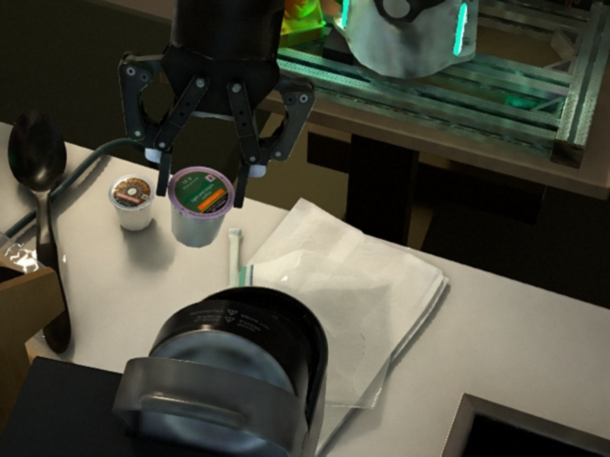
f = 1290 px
The photo places the cable at 91,160 at a depth of 1.44 m.
The camera sees the point at 40,436 at a depth of 0.88 m.
From the viewpoint of this photo, the white coffee pod at 135,191 is 1.37 m away.
Between the white stir stick at 233,274 and the point at 91,14, the more distant from the lens is the point at 91,14.
Looking through the camera, the point at 309,60 is about 1.67 m away.
